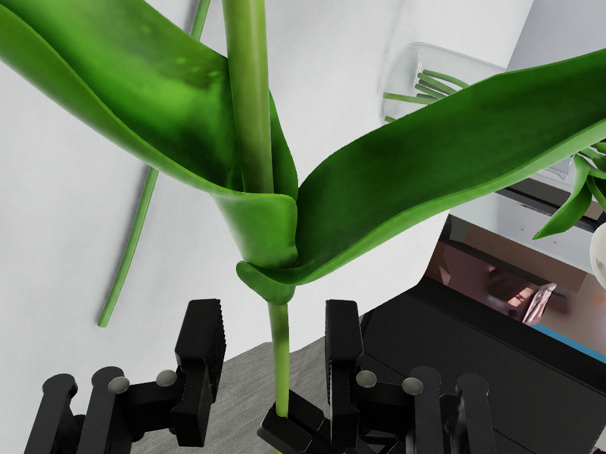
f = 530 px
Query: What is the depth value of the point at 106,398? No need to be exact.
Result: 5 inches
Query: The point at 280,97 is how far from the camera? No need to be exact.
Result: 14 inches
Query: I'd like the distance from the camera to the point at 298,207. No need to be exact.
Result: 4 inches
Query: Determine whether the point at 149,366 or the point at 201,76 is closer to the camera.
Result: the point at 201,76
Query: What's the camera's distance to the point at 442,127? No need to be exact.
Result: 3 inches
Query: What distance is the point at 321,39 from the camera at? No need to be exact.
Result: 14 inches
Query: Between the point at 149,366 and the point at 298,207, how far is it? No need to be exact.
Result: 11 inches
